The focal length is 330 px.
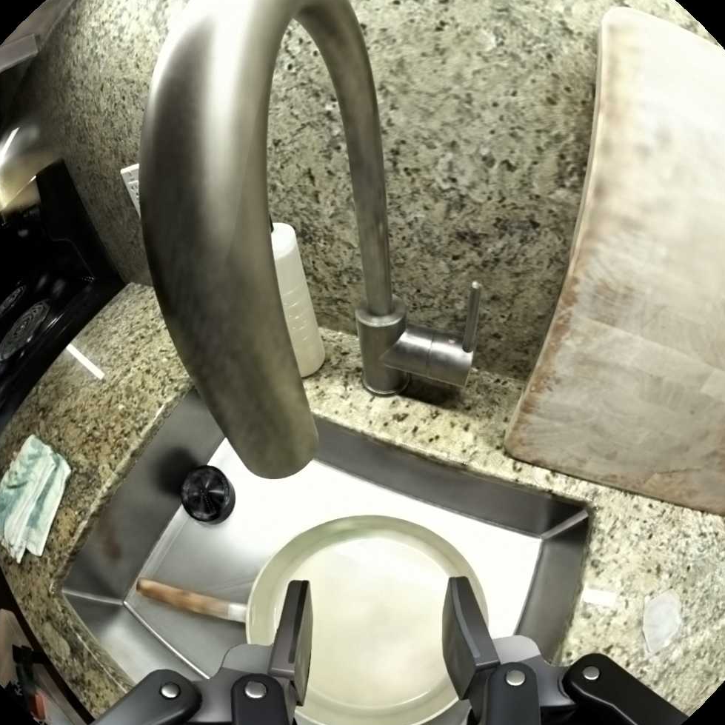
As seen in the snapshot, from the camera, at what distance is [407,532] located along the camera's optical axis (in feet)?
1.284

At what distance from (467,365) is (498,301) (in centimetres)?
7.2

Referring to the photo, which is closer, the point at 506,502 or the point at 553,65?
the point at 553,65

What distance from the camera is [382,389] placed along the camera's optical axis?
0.363m

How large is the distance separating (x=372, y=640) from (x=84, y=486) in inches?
16.58

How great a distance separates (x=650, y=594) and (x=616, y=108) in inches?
15.76

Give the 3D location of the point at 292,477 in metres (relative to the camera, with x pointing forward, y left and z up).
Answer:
(0.475, 0.107, -0.174)

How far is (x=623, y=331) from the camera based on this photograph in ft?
0.600

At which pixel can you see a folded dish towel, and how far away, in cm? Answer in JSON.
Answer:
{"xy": [20, 526], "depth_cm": 24.0}

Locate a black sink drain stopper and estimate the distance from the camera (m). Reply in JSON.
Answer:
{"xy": [221, 510], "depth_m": 0.420}

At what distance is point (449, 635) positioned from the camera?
7.2 centimetres

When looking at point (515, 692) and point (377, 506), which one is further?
point (377, 506)

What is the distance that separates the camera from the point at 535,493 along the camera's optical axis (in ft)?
0.943

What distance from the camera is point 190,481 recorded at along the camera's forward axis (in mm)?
450

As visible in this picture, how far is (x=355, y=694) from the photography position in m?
0.260

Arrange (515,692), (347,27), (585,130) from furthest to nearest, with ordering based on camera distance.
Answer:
(585,130), (347,27), (515,692)

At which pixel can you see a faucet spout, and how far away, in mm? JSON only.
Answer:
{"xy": [229, 365], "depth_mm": 56}

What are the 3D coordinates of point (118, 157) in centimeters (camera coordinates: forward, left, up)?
(34.1, 37.1, 31.4)

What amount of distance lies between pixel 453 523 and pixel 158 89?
0.482 metres

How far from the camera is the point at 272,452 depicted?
7.5cm
